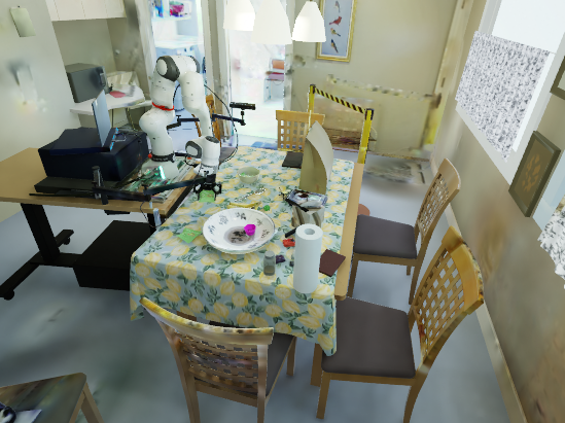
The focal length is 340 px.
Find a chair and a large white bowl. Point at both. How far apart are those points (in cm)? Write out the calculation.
Chair: pixel (231, 359), depth: about 116.3 cm
Large white bowl: pixel (216, 231), depth: about 163.7 cm
Gap in the image plane: about 42.5 cm
Depth gap = 163.7 - 116.3 = 47.4 cm
Straight-line distance = sqrt(gap in the image plane^2 + depth gap^2) = sqrt(42.5^2 + 47.4^2) = 63.7 cm
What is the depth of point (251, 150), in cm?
257.9
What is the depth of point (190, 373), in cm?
130.8
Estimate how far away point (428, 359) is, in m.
1.362
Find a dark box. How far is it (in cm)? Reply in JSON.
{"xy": [84, 145], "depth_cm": 175.3}
